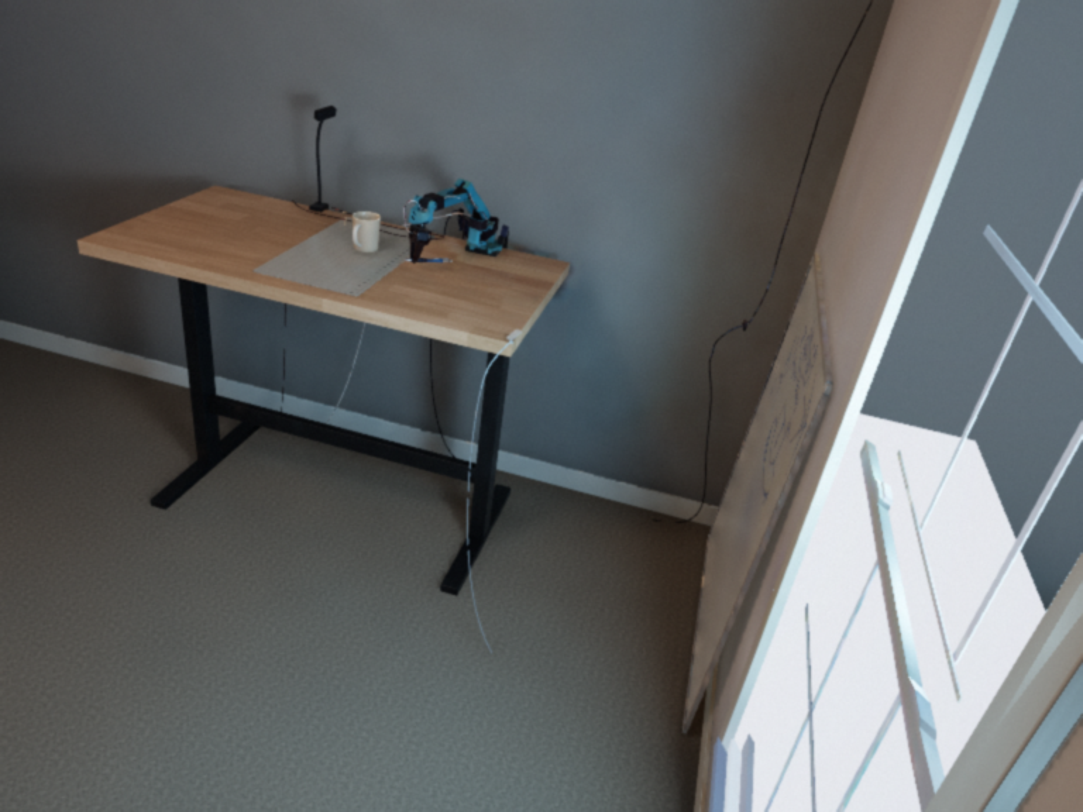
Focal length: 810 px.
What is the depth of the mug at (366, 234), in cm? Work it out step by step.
Real size ≈ 12.3 cm
Endpoints: (366, 211), (366, 252)
Size in pixels = 252 - 211 = 41 px
Distance from the camera = focal length × real size / size in pixels = 810 × 12.3 / 41 = 243.0 cm
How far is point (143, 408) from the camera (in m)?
3.108
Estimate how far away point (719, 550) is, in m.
2.482
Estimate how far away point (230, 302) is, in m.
3.039
